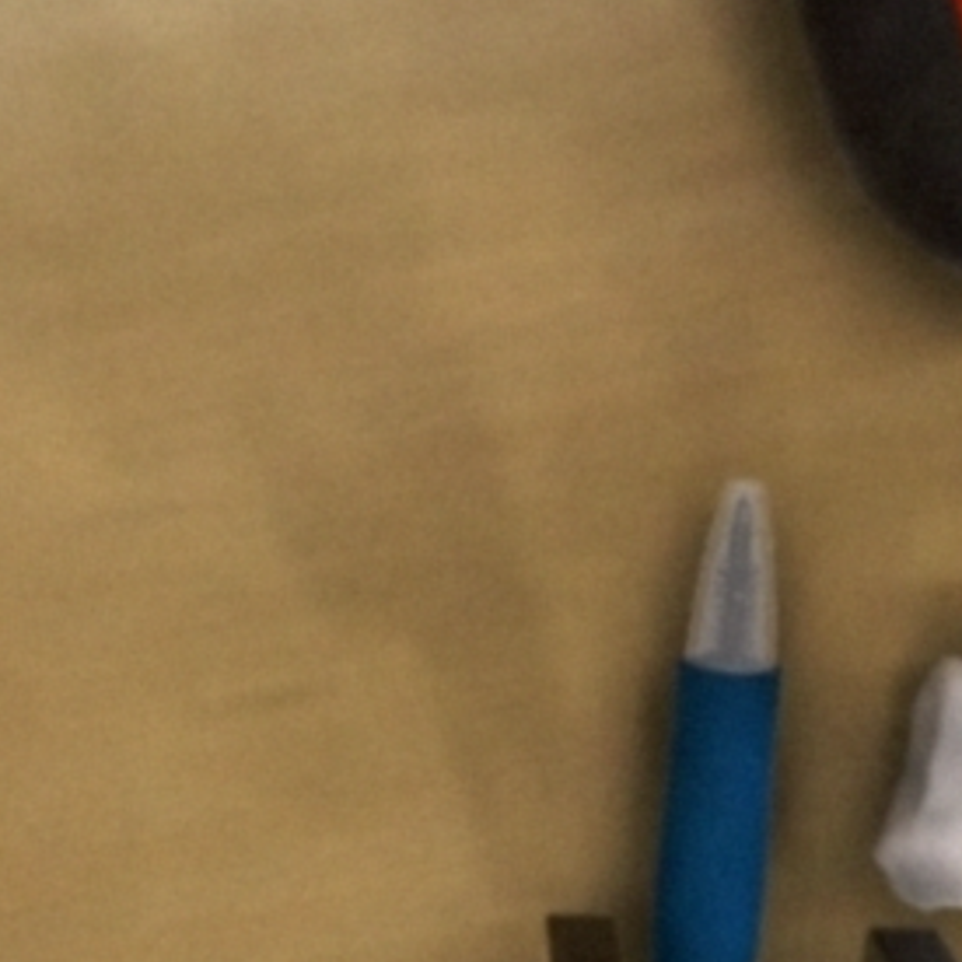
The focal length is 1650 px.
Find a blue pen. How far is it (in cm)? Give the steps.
Position in the image: (694, 949)
Endpoints: (657, 850), (769, 860)
Apparent span = sqrt((769 - 657)^2 + (860 - 850)^2) = 112 px
Real span ≈ 1.1 cm
Depth = focal length * real span / apparent span = 1650 * 1.1 / 112 = 16.2 cm
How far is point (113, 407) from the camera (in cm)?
16.5
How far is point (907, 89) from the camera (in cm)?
13.5
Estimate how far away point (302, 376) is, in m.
0.165
